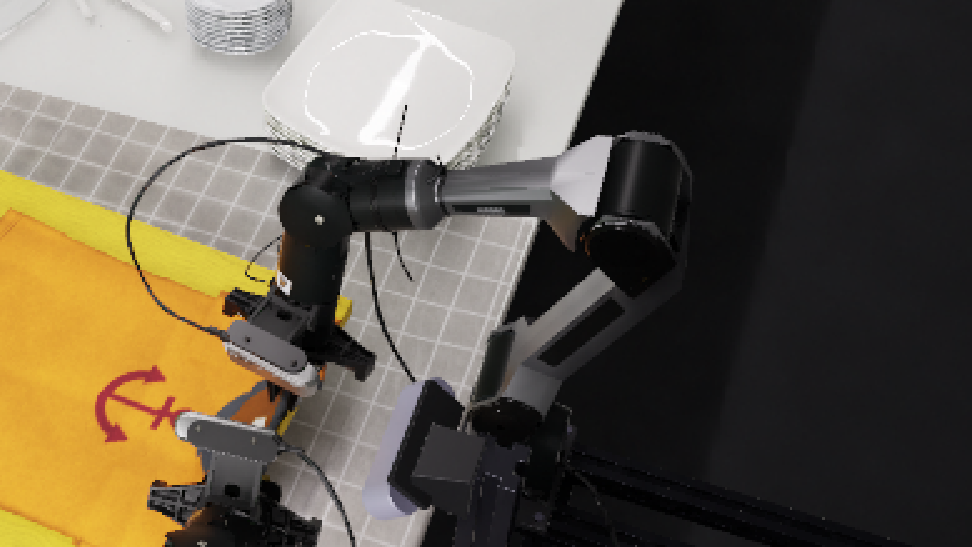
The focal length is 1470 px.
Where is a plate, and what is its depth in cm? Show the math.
Location: (333, 96)
Edges: (295, 50), (485, 119)
Size in the image = sqrt((485 - 295)**2 + (119 - 50)**2) = 202 px
Actual size ~ 23.5 cm
Distance from the camera = focal length * actual size / size in the image = 1470 * 23.5 / 202 = 171.0 cm
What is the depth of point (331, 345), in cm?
128.0
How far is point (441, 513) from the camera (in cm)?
224.1
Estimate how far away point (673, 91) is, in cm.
276.7
